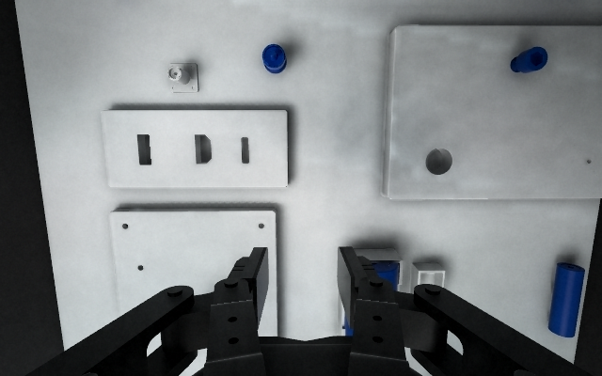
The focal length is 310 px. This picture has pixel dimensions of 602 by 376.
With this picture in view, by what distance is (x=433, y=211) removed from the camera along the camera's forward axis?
21.7cm

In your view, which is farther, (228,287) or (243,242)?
(243,242)

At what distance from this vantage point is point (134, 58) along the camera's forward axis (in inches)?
7.79

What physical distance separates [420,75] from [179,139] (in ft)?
0.508

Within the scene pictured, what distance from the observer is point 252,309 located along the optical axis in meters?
0.088

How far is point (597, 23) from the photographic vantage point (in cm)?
19.8

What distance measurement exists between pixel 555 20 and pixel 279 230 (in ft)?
0.731

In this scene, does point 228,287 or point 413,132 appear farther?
point 413,132

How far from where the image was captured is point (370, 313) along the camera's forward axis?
86 millimetres

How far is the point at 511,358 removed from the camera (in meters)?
0.076

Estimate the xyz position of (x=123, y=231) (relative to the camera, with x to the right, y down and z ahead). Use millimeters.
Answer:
(-118, 29, 209)

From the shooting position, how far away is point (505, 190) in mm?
201

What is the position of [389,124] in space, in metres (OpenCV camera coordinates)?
(0.056, -0.040, 0.196)

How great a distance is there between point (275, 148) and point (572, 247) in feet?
0.728

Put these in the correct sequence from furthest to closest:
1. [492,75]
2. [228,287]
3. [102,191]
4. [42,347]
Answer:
1. [42,347]
2. [102,191]
3. [492,75]
4. [228,287]

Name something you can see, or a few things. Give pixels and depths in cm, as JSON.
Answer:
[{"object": "small blue cylindrical fastener", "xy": [530, 63], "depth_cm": 17.4}, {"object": "blue cylinder", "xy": [559, 321], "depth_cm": 22.0}]

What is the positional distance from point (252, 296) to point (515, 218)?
19.7 cm

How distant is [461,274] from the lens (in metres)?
0.225
